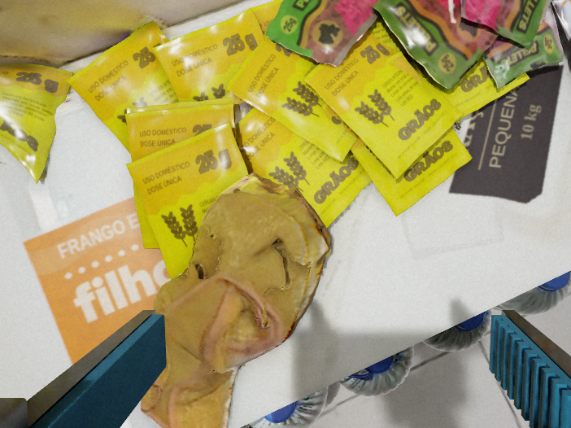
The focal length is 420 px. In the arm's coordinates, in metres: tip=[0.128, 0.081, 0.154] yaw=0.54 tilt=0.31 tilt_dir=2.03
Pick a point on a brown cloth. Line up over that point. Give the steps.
Brown cloth: pixel (263, 292)
Going straight down, the gripper lands at: (323, 300)
Gap right in the image ≈ -0.041 m
Gap up in the image ≈ 0.007 m
Image right, in the arm's axes = (cos(yaw), sin(yaw)) = (cos(0.54), sin(0.54)) = (0.858, 0.514)
Image up, in the arm's axes = (-sin(yaw), cos(yaw)) = (-0.514, 0.858)
Move = gap right * image right + gap up * image up = -0.041 * (0.858, 0.514) + 0.007 * (-0.514, 0.858) = (-0.039, -0.015) m
Target = tip + move = (0.128, 0.081) + (-0.039, -0.015) = (0.089, 0.066) m
Length of the move = sqrt((-0.039)^2 + (-0.015)^2) = 0.042 m
Lined up to begin with (within 0.02 m)? 0.042 >= 0.02, so no
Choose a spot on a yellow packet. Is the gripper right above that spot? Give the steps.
Yellow packet: pixel (381, 100)
Going straight down, the gripper lands at: (323, 300)
Gap right in the image ≈ 0.042 m
Gap up in the image ≈ 0.148 m
Image right, in the arm's axes = (cos(yaw), sin(yaw)) = (cos(0.54), sin(0.54)) = (0.858, 0.514)
Image up, in the arm's axes = (-sin(yaw), cos(yaw)) = (-0.514, 0.858)
Move = gap right * image right + gap up * image up = 0.042 * (0.858, 0.514) + 0.148 * (-0.514, 0.858) = (-0.040, 0.149) m
Target = tip + move = (0.128, 0.081) + (-0.040, 0.149) = (0.088, 0.230) m
Length of the move = sqrt((-0.040)^2 + 0.149^2) = 0.154 m
Lined up (within 0.02 m)? 0.154 >= 0.02, so no
